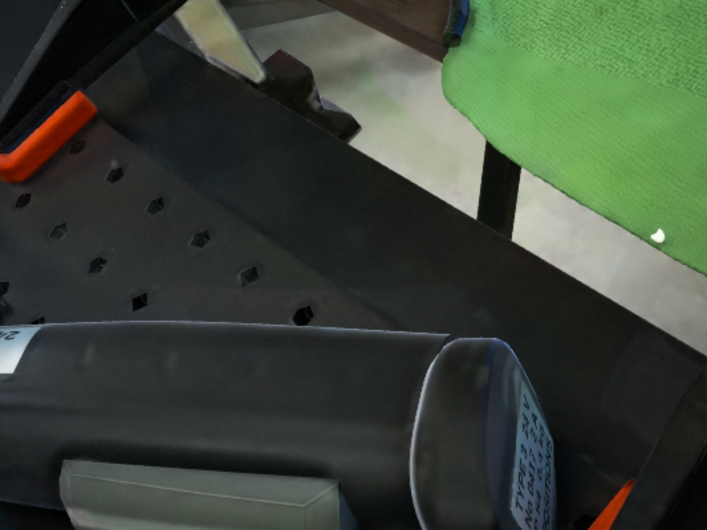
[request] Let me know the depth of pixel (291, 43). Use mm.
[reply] Approximately 1725 mm
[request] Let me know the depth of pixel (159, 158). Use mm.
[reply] Approximately 429 mm
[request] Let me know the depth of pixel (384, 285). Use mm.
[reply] Approximately 355 mm
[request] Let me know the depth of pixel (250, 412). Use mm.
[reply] Approximately 275 mm
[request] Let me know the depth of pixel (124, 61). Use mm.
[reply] Approximately 470 mm
